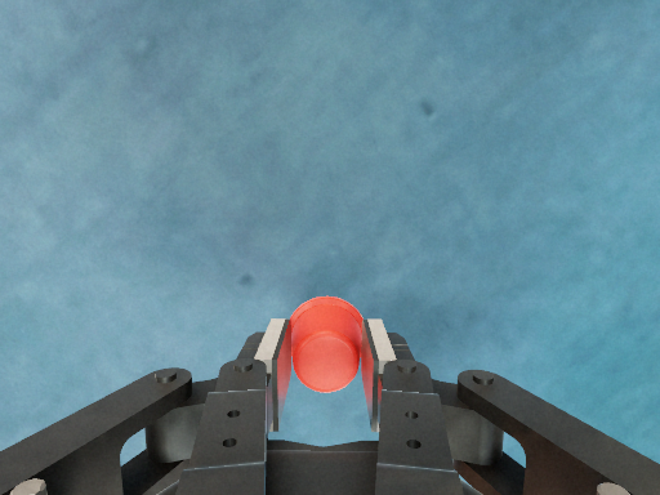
Depth-wise, of the surface at column 343, row 143 and the small red cup at pixel column 330, row 362, the nearer is the small red cup at pixel column 330, row 362.
The estimated depth of the surface at column 181, row 110 from the camera is eight inches.
The camera is separated from the surface at column 579, row 272 by eight inches.
The segment joining the small red cup at pixel column 330, row 362 and the surface at column 435, row 23 has a length of six inches.
The distance between the lens and the surface at column 236, row 13 is eight inches.
